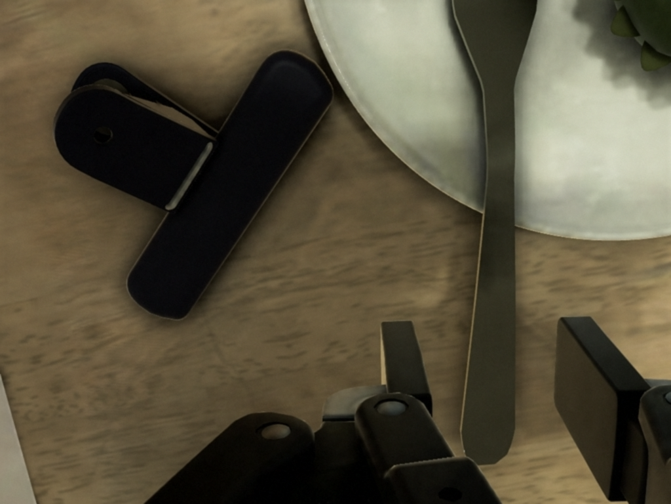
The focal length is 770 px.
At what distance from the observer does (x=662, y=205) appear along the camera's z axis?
209 mm

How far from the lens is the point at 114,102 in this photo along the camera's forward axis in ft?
0.628

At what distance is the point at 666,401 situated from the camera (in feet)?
0.400

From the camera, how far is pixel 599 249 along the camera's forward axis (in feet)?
0.756

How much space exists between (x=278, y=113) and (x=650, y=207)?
10.5 centimetres

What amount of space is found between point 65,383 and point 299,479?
0.157 meters

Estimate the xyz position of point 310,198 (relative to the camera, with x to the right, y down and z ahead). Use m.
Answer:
(-0.007, -0.016, 0.229)

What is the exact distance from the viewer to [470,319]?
0.238 metres

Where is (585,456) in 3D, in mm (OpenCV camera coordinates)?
(48, 39, 148)

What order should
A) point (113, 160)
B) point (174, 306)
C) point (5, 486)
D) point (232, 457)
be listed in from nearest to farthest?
point (232, 457) < point (113, 160) < point (174, 306) < point (5, 486)

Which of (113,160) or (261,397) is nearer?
(113,160)

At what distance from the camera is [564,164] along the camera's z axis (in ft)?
0.698

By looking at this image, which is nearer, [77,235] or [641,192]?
[641,192]

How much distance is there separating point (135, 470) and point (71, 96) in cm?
13.1

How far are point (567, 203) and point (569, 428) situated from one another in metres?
0.074

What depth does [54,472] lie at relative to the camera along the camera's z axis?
0.258 meters

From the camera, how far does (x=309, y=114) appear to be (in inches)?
8.31
